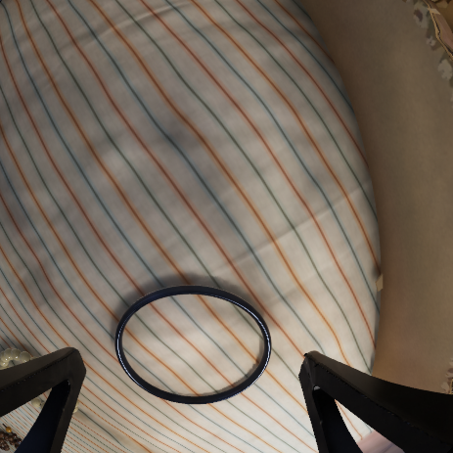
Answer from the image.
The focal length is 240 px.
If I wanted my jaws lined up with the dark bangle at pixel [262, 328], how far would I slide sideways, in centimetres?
It comes to 2.9 centimetres to the right.
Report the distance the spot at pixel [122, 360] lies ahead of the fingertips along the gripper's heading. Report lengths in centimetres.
Approximately 1.5 centimetres.
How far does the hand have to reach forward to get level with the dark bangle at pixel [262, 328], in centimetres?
That'd be 1.6 centimetres.
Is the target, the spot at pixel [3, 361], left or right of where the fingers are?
The spot at pixel [3, 361]? left.
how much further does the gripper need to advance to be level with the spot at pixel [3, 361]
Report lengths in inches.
0.5 inches ahead.
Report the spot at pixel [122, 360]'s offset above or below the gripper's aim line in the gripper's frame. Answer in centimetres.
Go 1.3 centimetres down.
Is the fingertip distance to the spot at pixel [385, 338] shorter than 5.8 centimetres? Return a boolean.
False
